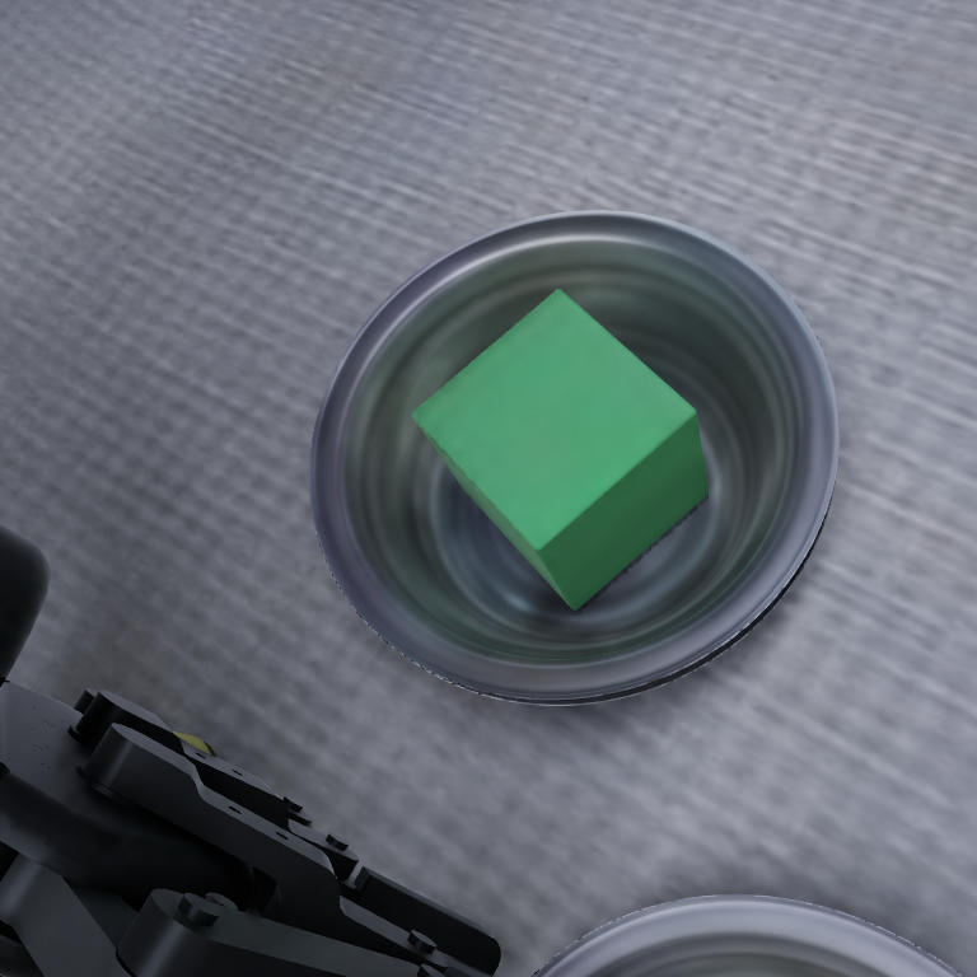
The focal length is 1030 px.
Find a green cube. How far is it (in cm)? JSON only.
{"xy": [621, 468], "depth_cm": 23.8}
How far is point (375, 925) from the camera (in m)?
0.17
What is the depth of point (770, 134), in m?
0.34
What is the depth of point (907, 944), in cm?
20.4
